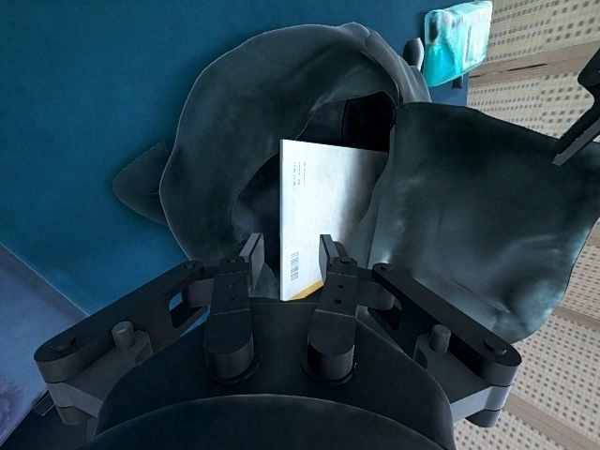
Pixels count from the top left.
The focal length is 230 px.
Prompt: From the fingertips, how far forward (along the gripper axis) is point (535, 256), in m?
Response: about 0.042m

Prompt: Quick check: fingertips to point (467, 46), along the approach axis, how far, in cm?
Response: about 27.3cm

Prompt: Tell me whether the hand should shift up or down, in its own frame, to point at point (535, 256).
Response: down

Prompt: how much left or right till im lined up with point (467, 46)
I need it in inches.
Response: 10.2in to the right

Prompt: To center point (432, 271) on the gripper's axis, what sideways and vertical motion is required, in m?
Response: 0.140m to the right, 0.054m down

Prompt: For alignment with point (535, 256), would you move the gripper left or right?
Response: right

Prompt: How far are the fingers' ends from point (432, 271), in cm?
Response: about 16.4cm

